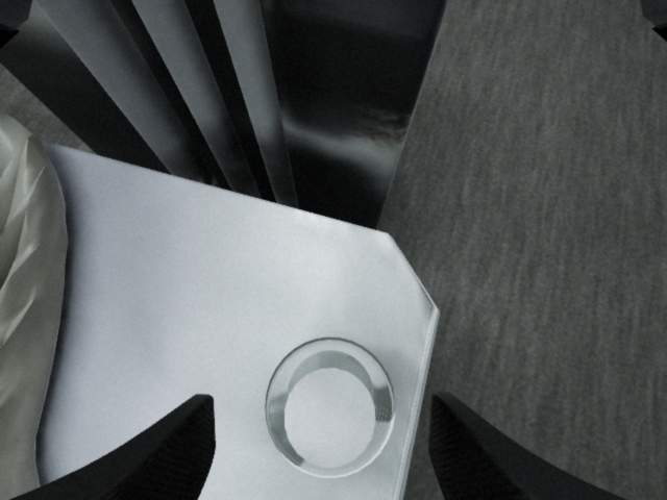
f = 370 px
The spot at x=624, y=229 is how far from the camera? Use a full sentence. From the lens, the spot at x=624, y=229 is about 920 mm away.
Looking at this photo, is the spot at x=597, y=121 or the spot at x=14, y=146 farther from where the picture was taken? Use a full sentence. From the camera's viewpoint, the farther of the spot at x=597, y=121 and the spot at x=14, y=146 is the spot at x=597, y=121.
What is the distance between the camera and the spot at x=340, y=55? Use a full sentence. From the viewpoint of this photo, the spot at x=340, y=55 is 275 mm away.
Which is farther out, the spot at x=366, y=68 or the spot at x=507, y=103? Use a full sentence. Depth comparison of the spot at x=366, y=68 and the spot at x=507, y=103: the farther is the spot at x=507, y=103.
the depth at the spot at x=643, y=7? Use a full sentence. From the lens, the spot at x=643, y=7 is about 12 mm away.
